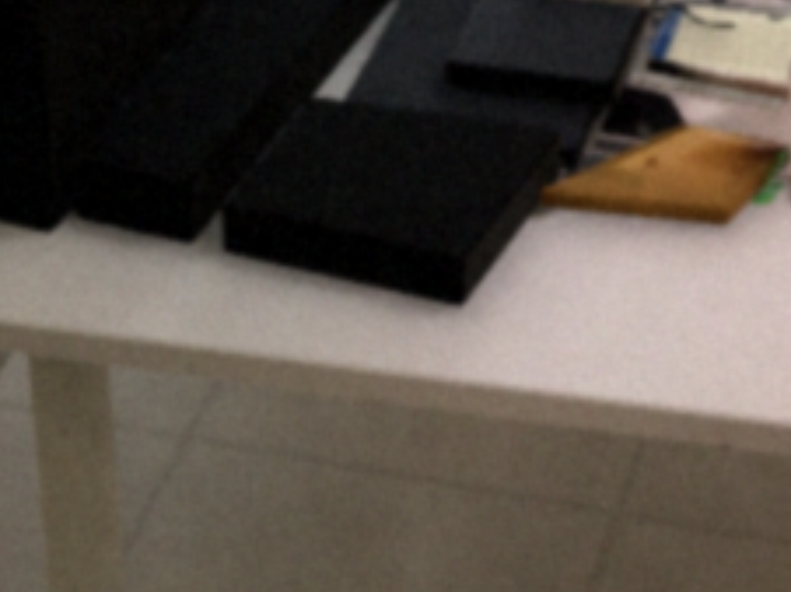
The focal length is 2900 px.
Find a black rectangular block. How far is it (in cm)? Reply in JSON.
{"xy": [446, 236], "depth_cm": 157.9}
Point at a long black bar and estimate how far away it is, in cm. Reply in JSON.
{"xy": [309, 8], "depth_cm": 176.1}
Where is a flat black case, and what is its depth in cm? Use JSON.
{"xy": [544, 61], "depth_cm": 172.8}
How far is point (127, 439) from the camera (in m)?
2.62
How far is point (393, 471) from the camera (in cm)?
259.5
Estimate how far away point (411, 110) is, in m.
1.68
